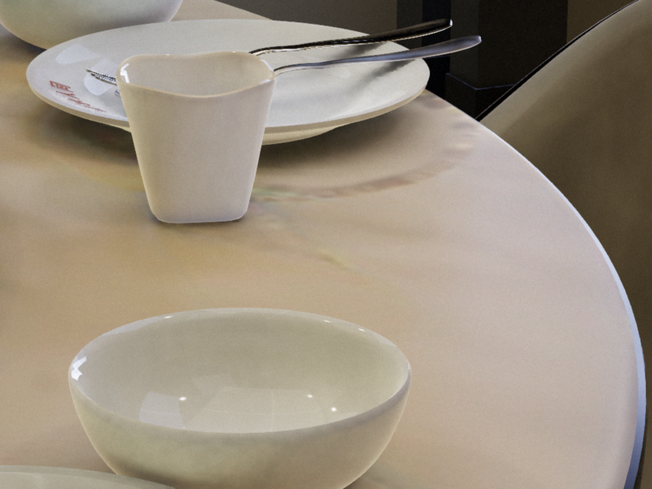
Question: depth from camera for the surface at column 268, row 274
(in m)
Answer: Around 1.17 m.

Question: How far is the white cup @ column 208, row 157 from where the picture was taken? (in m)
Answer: Roughly 1.21 m.

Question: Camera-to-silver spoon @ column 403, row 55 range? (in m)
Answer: Roughly 1.41 m.

